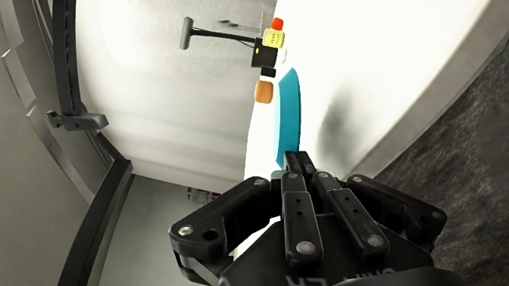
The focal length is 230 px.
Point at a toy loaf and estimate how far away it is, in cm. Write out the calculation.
Location: (263, 92)
Edges: (262, 103), (265, 80)
Size in the image = sqrt((265 - 262)**2 + (103 - 80)**2) = 23 px
Physical size ~ 6.4 cm
Distance = focal length * physical size / size in the image = 230 * 6.4 / 23 = 64.0 cm
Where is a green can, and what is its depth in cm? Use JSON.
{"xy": [274, 41], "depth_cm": 52.5}
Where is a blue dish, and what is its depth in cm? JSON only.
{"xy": [282, 136], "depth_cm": 16.6}
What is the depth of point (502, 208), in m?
0.474
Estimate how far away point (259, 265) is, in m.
0.073
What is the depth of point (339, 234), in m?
0.085
